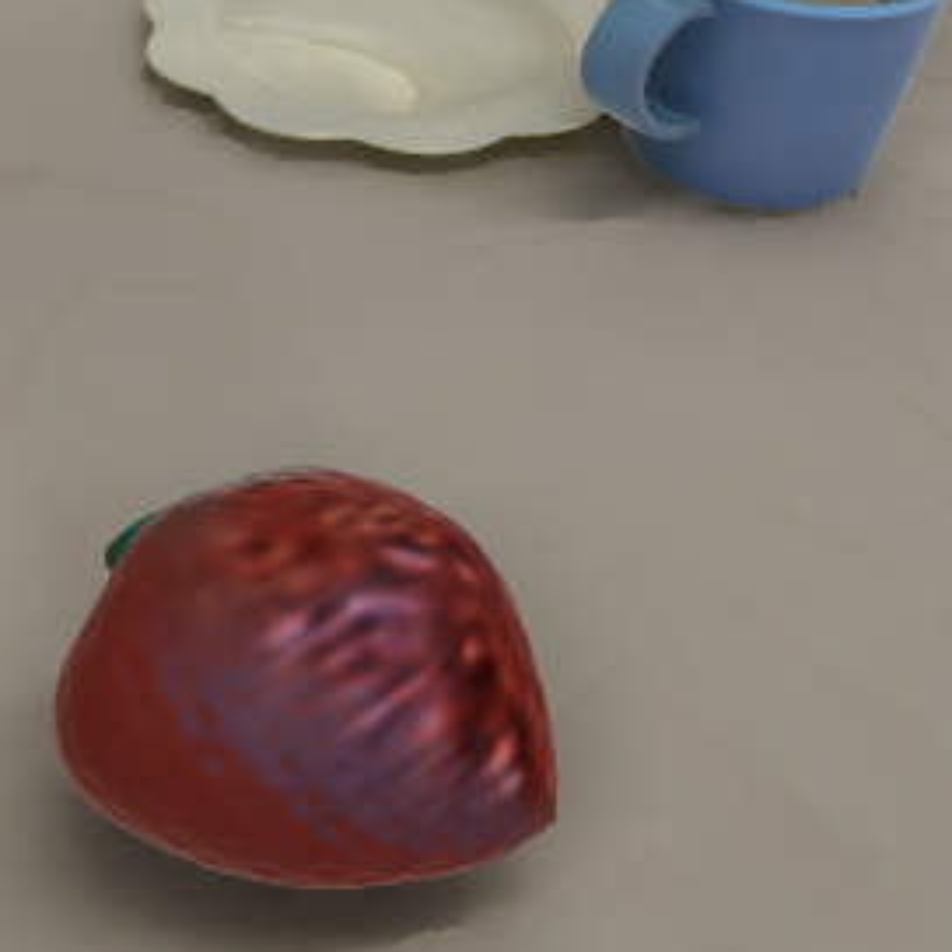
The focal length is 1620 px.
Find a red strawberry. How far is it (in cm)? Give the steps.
Position in the image: (372, 645)
Opposite edges: (60, 677), (542, 677)
Size in the image = 542 - 60 = 482 px
True size ≈ 4.4 cm
Depth = focal length * true size / size in the image = 1620 * 4.4 / 482 = 14.8 cm
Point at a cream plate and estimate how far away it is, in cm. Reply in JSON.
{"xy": [516, 57], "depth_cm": 31.9}
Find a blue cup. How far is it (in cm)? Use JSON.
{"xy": [841, 68], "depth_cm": 26.3}
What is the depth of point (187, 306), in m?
0.244
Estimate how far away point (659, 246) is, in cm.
27.0
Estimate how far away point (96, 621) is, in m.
0.147
